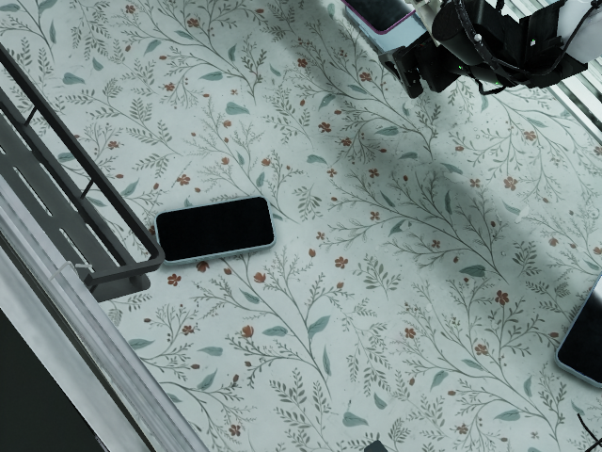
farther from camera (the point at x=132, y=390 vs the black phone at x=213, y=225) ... black phone at x=213, y=225
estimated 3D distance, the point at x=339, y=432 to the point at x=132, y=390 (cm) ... 48
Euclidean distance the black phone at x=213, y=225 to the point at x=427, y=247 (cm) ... 28
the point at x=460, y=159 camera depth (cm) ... 198
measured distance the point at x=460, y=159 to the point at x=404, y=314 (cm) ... 23
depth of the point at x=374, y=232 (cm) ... 194
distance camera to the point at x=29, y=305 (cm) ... 190
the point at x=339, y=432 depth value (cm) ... 182
